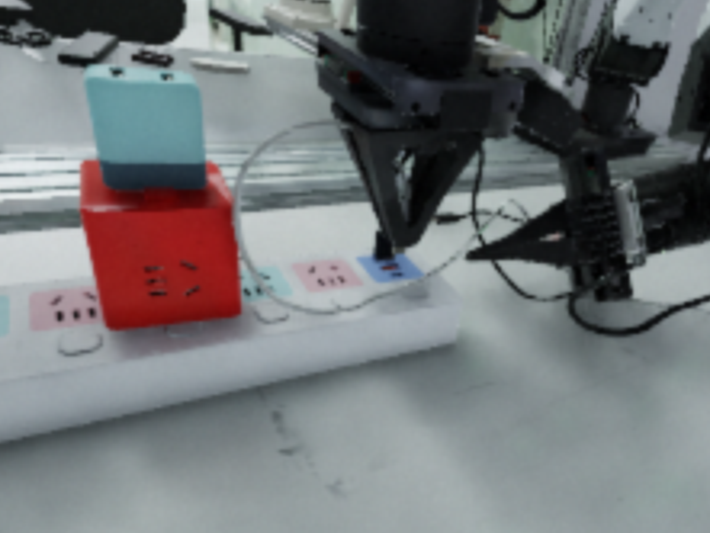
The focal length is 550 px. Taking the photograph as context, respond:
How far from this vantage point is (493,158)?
0.643m

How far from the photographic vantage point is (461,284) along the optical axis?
403 millimetres

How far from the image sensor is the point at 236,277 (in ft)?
0.922

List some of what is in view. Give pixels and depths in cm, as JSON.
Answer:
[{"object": "blue plug", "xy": [168, 120], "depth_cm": 25.6}, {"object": "red cube plug adapter", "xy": [194, 258], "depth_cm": 26.9}]

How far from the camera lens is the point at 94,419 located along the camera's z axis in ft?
0.871

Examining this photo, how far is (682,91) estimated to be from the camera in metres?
0.360

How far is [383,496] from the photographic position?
0.762ft

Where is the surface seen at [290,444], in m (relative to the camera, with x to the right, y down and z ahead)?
(-0.025, 0.086, 0.258)

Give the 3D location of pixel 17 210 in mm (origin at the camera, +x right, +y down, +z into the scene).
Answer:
(-216, -31, 433)

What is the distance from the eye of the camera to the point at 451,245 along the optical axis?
0.460 metres

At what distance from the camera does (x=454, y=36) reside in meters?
0.251
